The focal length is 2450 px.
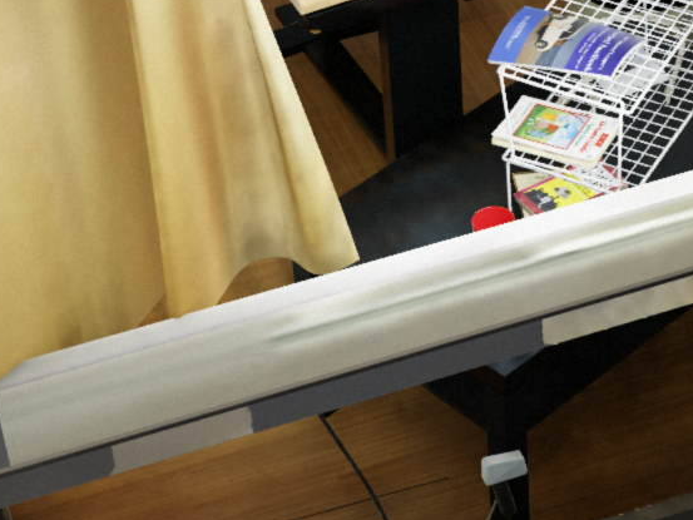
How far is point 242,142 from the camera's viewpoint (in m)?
3.811

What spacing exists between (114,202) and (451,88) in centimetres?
139.9

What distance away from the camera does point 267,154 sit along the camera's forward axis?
150.83 inches

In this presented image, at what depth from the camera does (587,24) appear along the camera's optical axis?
13.736 ft

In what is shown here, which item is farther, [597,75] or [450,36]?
[450,36]

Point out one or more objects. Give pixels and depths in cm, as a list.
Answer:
- white wire shelf (504, 98): 418.1 cm
- white rectangular book (553, 142): 426.6 cm

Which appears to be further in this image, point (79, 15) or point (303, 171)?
point (303, 171)

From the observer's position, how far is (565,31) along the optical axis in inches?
163.82

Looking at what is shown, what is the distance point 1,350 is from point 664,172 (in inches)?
54.54

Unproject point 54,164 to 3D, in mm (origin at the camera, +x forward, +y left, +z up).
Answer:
(3620, 431, 141)

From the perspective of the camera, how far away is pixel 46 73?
11.524 feet

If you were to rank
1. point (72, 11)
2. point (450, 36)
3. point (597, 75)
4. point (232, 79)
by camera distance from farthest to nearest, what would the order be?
point (450, 36)
point (597, 75)
point (232, 79)
point (72, 11)

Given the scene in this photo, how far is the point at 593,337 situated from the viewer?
4.521m

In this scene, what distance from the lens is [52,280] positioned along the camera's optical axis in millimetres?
3747

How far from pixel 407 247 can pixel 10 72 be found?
1107 mm

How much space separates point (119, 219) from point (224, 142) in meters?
0.204

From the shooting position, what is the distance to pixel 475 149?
4.587m

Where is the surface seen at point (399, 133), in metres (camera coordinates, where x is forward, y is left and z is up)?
(5.004, -0.107, 0.258)
